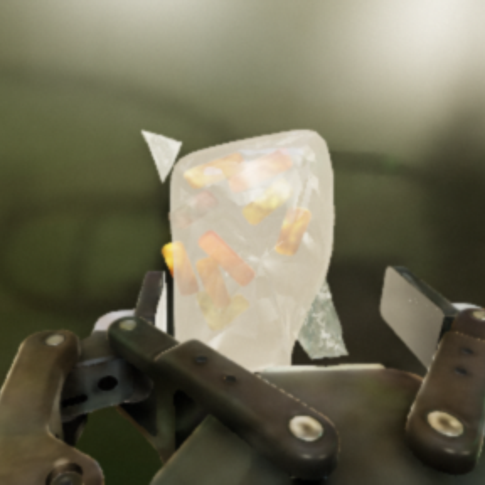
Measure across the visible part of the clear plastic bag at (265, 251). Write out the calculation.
Actual size: about 8.7 cm
Edge pixels: (165, 260), (331, 246)
Size in the image = sqrt((331 - 165)^2 + (260 - 246)^2) = 167 px
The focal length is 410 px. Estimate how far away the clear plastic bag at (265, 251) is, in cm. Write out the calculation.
Depth = focal length * actual size / size in the image = 410 * 8.7 / 167 = 21.4 cm
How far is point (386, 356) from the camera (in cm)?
25.9
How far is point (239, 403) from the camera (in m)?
0.078
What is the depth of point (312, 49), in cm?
19.5
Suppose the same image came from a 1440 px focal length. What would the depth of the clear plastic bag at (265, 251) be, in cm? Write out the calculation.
Depth = focal length * actual size / size in the image = 1440 * 8.7 / 167 = 75.0 cm
